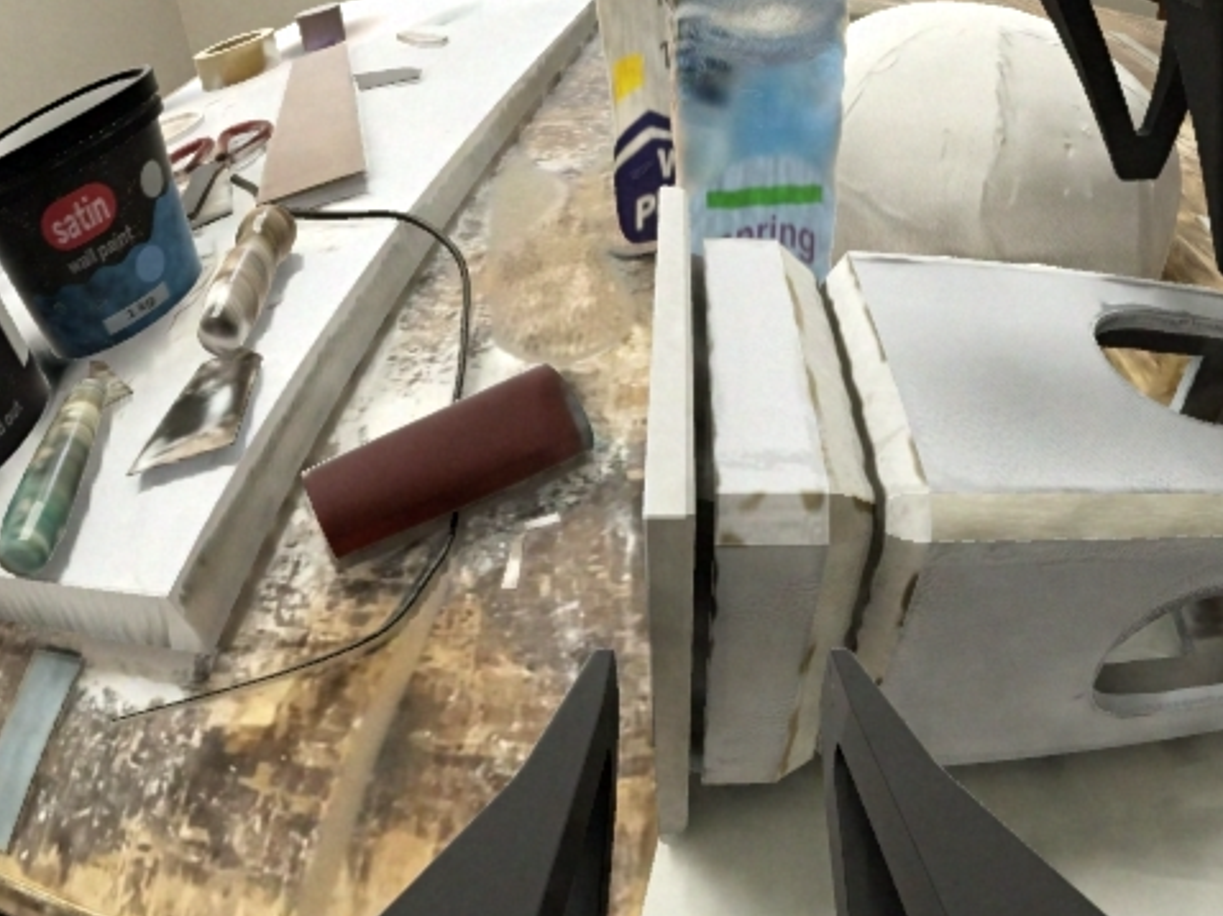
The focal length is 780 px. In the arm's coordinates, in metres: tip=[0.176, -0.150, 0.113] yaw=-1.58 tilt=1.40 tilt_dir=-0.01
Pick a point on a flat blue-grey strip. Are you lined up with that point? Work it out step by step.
Flat blue-grey strip: pixel (29, 743)
Spot straight below the gripper: (718, 851)
Error right in the image ≈ -0.255 m
Error up in the image ≈ 0.013 m
Image right, in the arm's axes = (cos(yaw), sin(yaw)) = (cos(-1.58), sin(-1.58)) = (-0.009, -1.000)
Image up, in the arm's axes = (-sin(yaw), cos(yaw)) = (1.000, -0.009)
Move = error right · image right + error up · image up = -0.255 · (-0.009, -1.000) + 0.013 · (1.000, -0.009) = (0.015, 0.255) m
Target = tip + move = (0.176, -0.150) + (0.015, 0.255) = (0.191, 0.105) m
Length of the move = √(0.015² + 0.255²) = 0.255 m
Lined up (within 0.02 m)? 0.255 ≥ 0.02, so no
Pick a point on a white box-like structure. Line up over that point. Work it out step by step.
White box-like structure: pixel (973, 469)
Spot straight below the gripper: (718, 851)
Error right in the image ≈ 0.048 m
Error up in the image ≈ 0.034 m
Image right, in the arm's axes = (cos(yaw), sin(yaw)) = (cos(-1.58), sin(-1.58)) = (-0.009, -1.000)
Image up, in the arm's axes = (-sin(yaw), cos(yaw)) = (1.000, -0.009)
Move = error right · image right + error up · image up = 0.048 · (-0.009, -1.000) + 0.034 · (1.000, -0.009) = (0.034, -0.048) m
Target = tip + move = (0.176, -0.150) + (0.034, -0.048) = (0.210, -0.198) m
Length of the move = √(0.034² + (-0.048)²) = 0.059 m
Already lined up (within 0.02 m)? 0.059 ≥ 0.02, so no
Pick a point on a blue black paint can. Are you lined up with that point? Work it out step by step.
Blue black paint can: pixel (78, 267)
Spot straight below the gripper: (718, 851)
Error right in the image ≈ -0.302 m
Error up in the image ≈ 0.215 m
Image right, in the arm's axes = (cos(yaw), sin(yaw)) = (cos(-1.58), sin(-1.58)) = (-0.009, -1.000)
Image up, in the arm's axes = (-sin(yaw), cos(yaw)) = (1.000, -0.009)
Move = error right · image right + error up · image up = -0.302 · (-0.009, -1.000) + 0.215 · (1.000, -0.009) = (0.218, 0.300) m
Target = tip + move = (0.176, -0.150) + (0.218, 0.300) = (0.394, 0.150) m
Length of the move = √(0.218² + 0.300²) = 0.371 m
Lined up (within 0.02 m)? 0.371 ≥ 0.02, so no
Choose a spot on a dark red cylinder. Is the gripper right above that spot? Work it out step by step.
Dark red cylinder: pixel (390, 469)
Spot straight below the gripper: (718, 851)
Error right in the image ≈ -0.113 m
Error up in the image ≈ 0.124 m
Image right, in the arm's axes = (cos(yaw), sin(yaw)) = (cos(-1.58), sin(-1.58)) = (-0.009, -1.000)
Image up, in the arm's axes = (-sin(yaw), cos(yaw)) = (1.000, -0.009)
Move = error right · image right + error up · image up = -0.113 · (-0.009, -1.000) + 0.124 · (1.000, -0.009) = (0.125, 0.112) m
Target = tip + move = (0.176, -0.150) + (0.125, 0.112) = (0.301, -0.038) m
Length of the move = √(0.125² + 0.112²) = 0.168 m
Lined up (within 0.02 m)? 0.168 ≥ 0.02, so no
